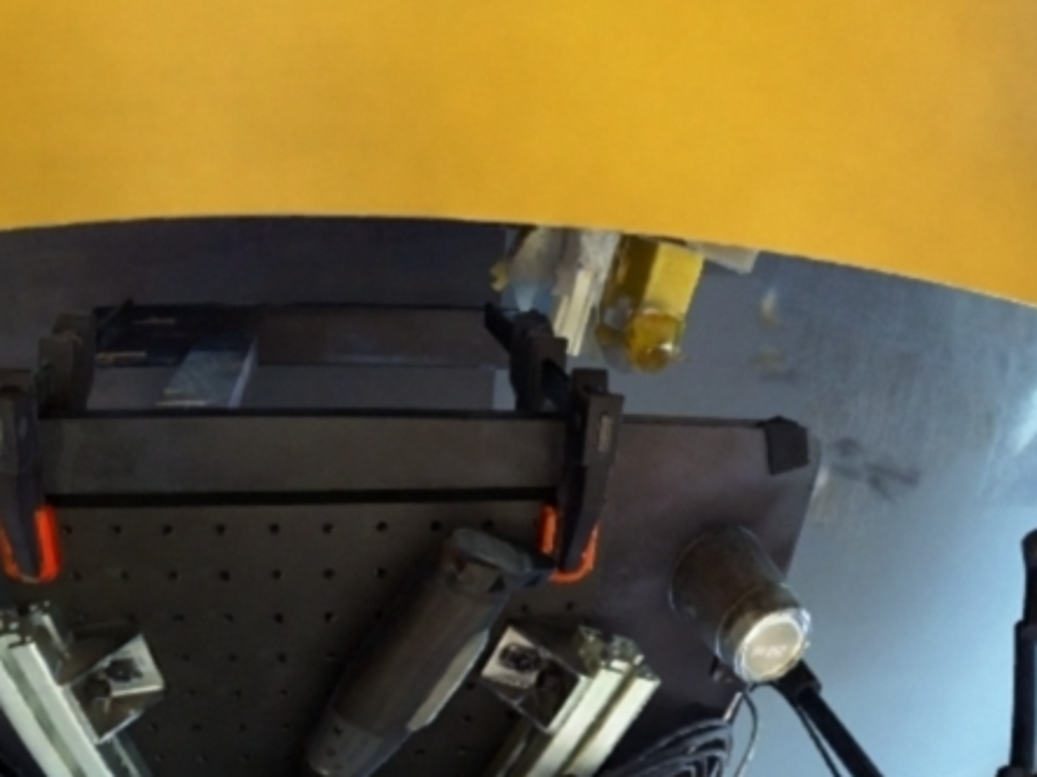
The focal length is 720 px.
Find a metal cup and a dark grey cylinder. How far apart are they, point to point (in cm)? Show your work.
Metal cup: at (701, 583), depth ~ 36.3 cm
Dark grey cylinder: at (356, 714), depth ~ 34.6 cm
Offset in the image plane ~ 19.2 cm
Depth offset = 36.3 - 34.6 = 1.7 cm
Straight-line distance = sqrt(offset in the image plane**2 + depth offset**2) = sqrt(19.2**2 + 1.7**2) = 19.3 cm
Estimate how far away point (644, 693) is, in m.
0.357
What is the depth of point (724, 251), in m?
0.631
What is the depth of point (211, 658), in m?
0.364
